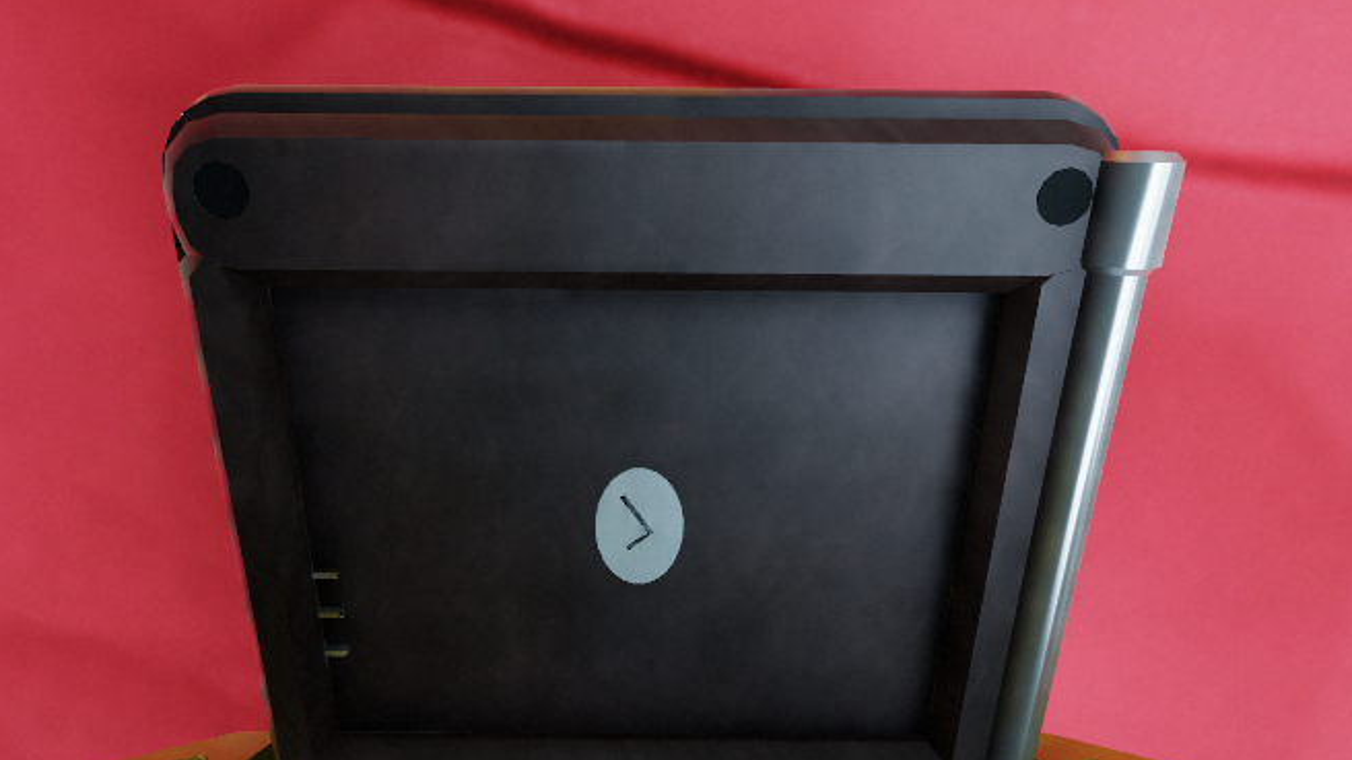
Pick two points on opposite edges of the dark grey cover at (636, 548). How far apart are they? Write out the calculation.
Physical span: about 6.5 cm
Opposite edges: (232, 548), (1084, 548)
Span in pixels = 1084 - 232 = 852 px
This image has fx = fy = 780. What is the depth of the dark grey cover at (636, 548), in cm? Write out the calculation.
Depth = focal length * physical span / span in pixels = 780 * 6.5 / 852 = 6.0 cm
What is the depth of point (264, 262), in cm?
5.3
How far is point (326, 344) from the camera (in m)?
0.06
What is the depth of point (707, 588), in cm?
6.7
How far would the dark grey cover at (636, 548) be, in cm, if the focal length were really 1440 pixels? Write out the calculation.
Depth = focal length * physical span / span in pixels = 1440 * 6.5 / 852 = 11.0 cm
